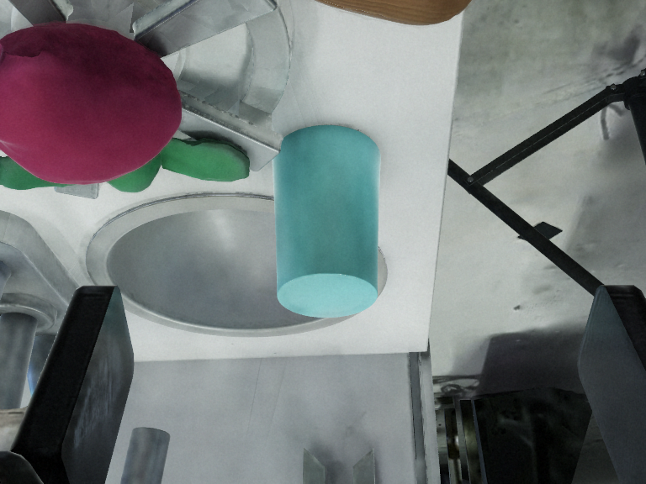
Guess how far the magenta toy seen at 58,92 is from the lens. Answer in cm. 19.4
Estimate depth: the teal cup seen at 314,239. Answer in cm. 28.4
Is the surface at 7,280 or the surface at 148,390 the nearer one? surface at 7,280
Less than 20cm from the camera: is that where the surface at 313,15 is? no
